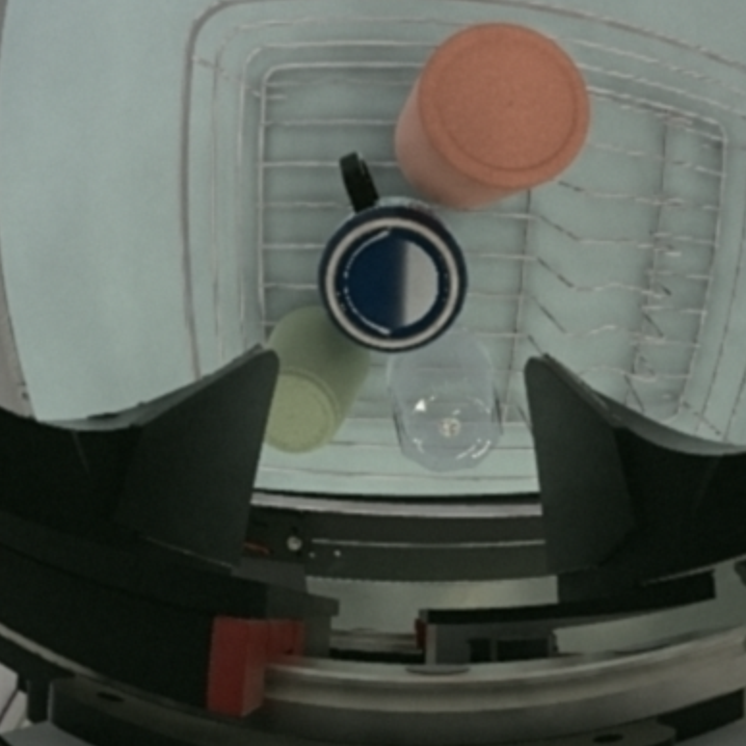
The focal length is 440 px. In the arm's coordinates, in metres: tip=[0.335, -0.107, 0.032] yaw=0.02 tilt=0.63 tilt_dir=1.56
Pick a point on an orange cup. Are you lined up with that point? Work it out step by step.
Orange cup: pixel (473, 97)
Spot straight below the gripper: (400, 282)
Gap right in the picture ≈ 0.025 m
Gap up in the picture ≈ 0.084 m
Picture right, in the arm's axes = (cos(yaw), sin(yaw)) = (cos(0.02), sin(0.02)) = (1.000, 0.020)
Picture up, in the arm's axes = (-sin(yaw), cos(yaw)) = (-0.020, 1.000)
Move = gap right × picture right + gap up × picture up = 0.025 × (1.000, 0.020) + 0.084 × (-0.020, 1.000) = (0.023, 0.085) m
New position = tip + move = (0.335, -0.107) + (0.023, 0.085) = (0.358, -0.022) m
Length of the move = √(0.023² + 0.085²) = 0.088 m
Lined up (within 0.02 m)? 0.088 ≥ 0.02, so no
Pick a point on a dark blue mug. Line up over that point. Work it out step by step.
Dark blue mug: pixel (374, 259)
Spot straight below the gripper: (400, 282)
Gap right in the picture ≈ -0.014 m
Gap up in the picture ≈ 0.012 m
Picture right, in the arm's axes = (cos(yaw), sin(yaw)) = (cos(0.02), sin(0.02)) = (1.000, 0.020)
Picture up, in the arm's axes = (-sin(yaw), cos(yaw)) = (-0.020, 1.000)
Move = gap right × picture right + gap up × picture up = -0.014 × (1.000, 0.020) + 0.012 × (-0.020, 1.000) = (-0.014, 0.012) m
New position = tip + move = (0.335, -0.107) + (-0.014, 0.012) = (0.321, -0.095) m
Length of the move = √((-0.014)² + 0.012²) = 0.018 m
Lined up before the move (within 0.02 m)? 0.018 < 0.02, so yes
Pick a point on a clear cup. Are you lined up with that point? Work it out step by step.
Clear cup: pixel (457, 388)
Spot straight below the gripper: (400, 282)
Gap right in the picture ≈ 0.034 m
Gap up in the picture ≈ -0.060 m
Picture right, in the arm's axes = (cos(yaw), sin(yaw)) = (cos(0.02), sin(0.02)) = (1.000, 0.020)
Picture up, in the arm's axes = (-sin(yaw), cos(yaw)) = (-0.020, 1.000)
Move = gap right × picture right + gap up × picture up = 0.034 × (1.000, 0.020) + (-0.060) × (-0.020, 1.000) = (0.035, -0.059) m
New position = tip + move = (0.335, -0.107) + (0.035, -0.059) = (0.370, -0.166) m
Length of the move = √(0.035² + (-0.059)²) = 0.069 m
Lined up (within 0.02 m)? 0.069 ≥ 0.02, so no
